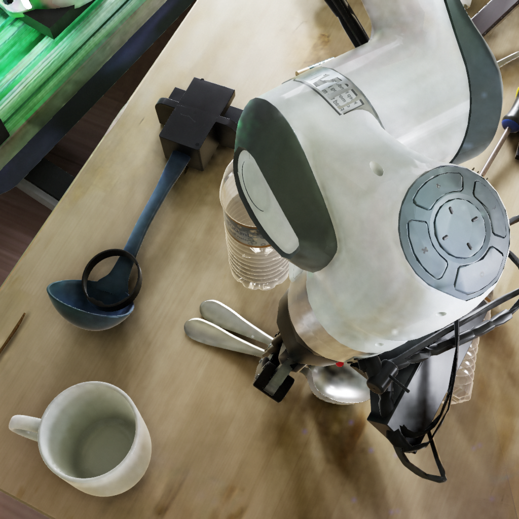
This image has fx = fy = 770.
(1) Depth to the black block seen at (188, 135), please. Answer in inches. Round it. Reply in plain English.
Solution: Estimated at 32 in.
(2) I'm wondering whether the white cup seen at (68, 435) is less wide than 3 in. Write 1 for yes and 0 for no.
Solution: 0
